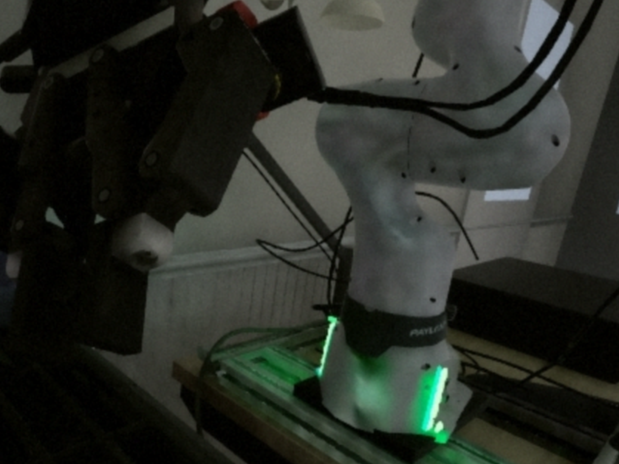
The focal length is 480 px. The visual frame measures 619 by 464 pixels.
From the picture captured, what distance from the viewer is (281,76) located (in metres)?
0.262

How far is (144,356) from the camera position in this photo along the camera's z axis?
1.031m

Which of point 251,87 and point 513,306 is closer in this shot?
point 251,87

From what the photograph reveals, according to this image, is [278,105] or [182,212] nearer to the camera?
[182,212]

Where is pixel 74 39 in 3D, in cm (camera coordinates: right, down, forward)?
(-9.4, -7.6, 18.3)

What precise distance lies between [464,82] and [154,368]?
887 mm

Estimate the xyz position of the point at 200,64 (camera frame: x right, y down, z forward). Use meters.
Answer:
(-0.034, -0.050, 0.145)

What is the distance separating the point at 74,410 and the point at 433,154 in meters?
0.428

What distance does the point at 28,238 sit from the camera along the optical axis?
148 millimetres

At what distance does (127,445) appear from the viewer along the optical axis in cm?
42.8

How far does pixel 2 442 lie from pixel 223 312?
2.515ft

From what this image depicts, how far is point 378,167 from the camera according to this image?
535mm

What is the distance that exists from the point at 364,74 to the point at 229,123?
52.53 inches

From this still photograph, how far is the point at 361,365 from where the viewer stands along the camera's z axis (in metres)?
0.555

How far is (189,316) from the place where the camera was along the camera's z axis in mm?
1112

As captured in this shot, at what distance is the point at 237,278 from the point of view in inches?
47.49

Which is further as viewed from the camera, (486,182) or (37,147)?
(486,182)
